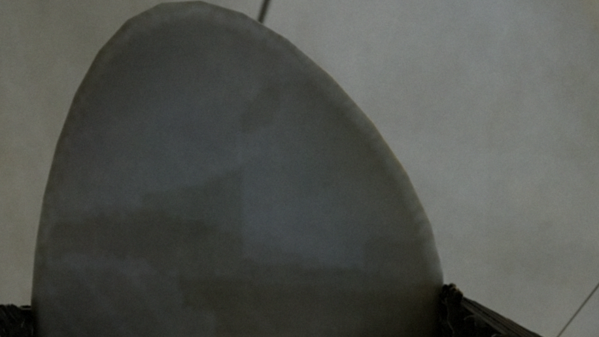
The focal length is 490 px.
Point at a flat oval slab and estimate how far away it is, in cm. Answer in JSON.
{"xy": [279, 312], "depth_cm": 9.5}
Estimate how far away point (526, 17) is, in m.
0.237
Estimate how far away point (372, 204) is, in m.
0.091
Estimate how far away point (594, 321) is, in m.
0.378
